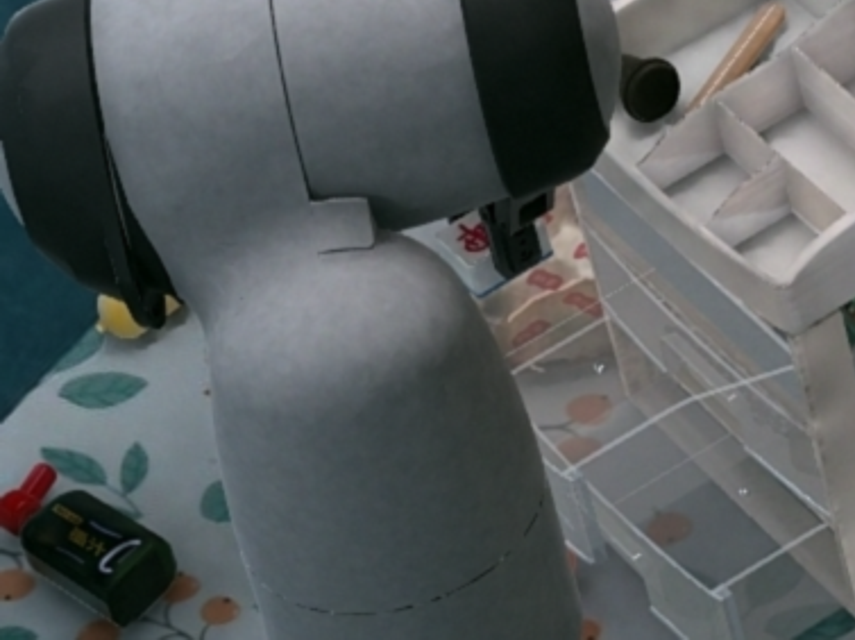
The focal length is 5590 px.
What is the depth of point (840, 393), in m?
2.540
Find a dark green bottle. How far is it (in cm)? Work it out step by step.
Position in the image: (119, 588)
Opposite edges: (57, 585), (109, 506)
Size in pixels = sqrt((109 - 57)**2 + (585 - 506)**2) = 95 px
True size ~ 4.6 cm
Depth = focal length * true size / size in pixels = 5590 * 4.6 / 95 = 270.7 cm
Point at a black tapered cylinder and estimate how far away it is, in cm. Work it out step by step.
Position in the image: (656, 80)
Opposite edges: (646, 122), (652, 56)
Size in pixels = sqrt((652 - 646)**2 + (122 - 56)**2) = 66 px
True size ~ 3.1 cm
Depth = focal length * true size / size in pixels = 5590 * 3.1 / 66 = 262.6 cm
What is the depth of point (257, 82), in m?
1.885
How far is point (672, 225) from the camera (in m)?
2.549
